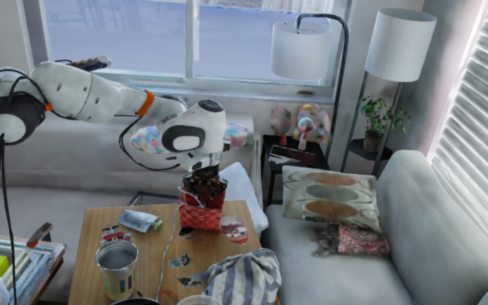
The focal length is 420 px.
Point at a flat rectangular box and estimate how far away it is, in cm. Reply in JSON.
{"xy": [299, 157], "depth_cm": 232.8}
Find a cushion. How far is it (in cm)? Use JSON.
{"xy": [336, 200], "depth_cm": 206.1}
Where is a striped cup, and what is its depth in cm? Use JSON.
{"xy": [116, 271], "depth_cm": 93.8}
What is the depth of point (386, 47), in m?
2.04
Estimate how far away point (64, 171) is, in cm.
239.5
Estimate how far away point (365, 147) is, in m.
2.42
